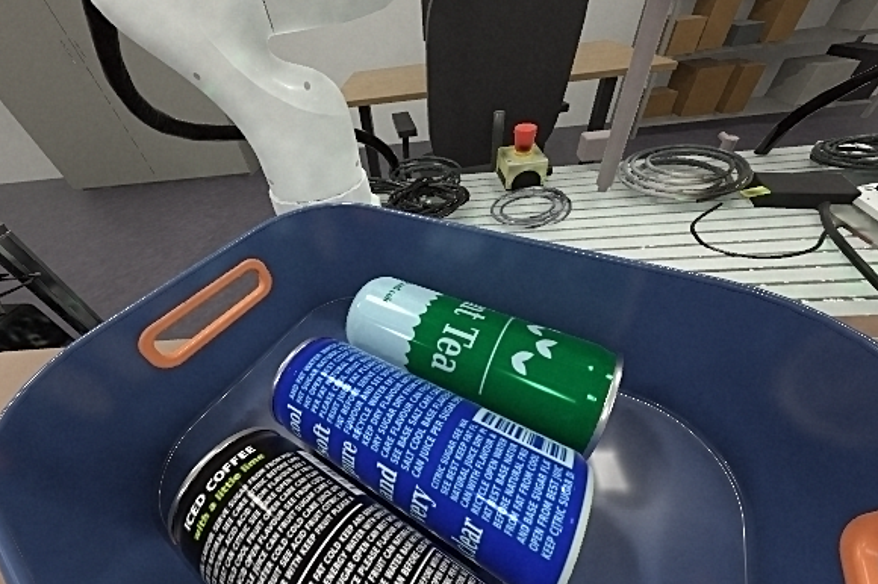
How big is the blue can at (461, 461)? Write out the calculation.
True span ≈ 13.3 cm
Opposite edges: (296, 346), (581, 545)
Apparent span = √((581 − 296)² + (545 − 346)²) = 348 px
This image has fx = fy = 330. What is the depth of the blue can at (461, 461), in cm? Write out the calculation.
Depth = focal length × true span ÷ apparent span = 330 × 13.3 ÷ 348 = 12.6 cm
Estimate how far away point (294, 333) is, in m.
0.245
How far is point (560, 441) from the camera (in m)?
0.140
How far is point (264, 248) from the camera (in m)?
0.213
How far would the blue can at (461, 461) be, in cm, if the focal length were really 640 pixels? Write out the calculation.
Depth = focal length × true span ÷ apparent span = 640 × 13.3 ÷ 348 = 24.5 cm
